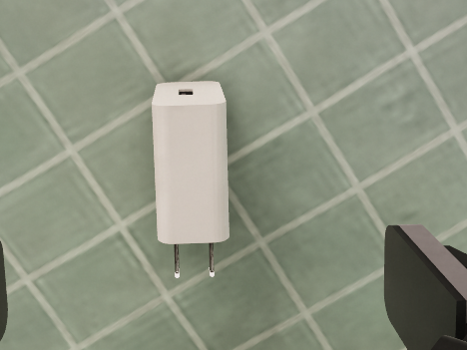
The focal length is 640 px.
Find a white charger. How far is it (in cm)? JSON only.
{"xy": [200, 210], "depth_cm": 22.1}
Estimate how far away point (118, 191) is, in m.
0.273
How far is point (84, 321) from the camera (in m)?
0.283
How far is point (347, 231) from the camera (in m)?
0.277
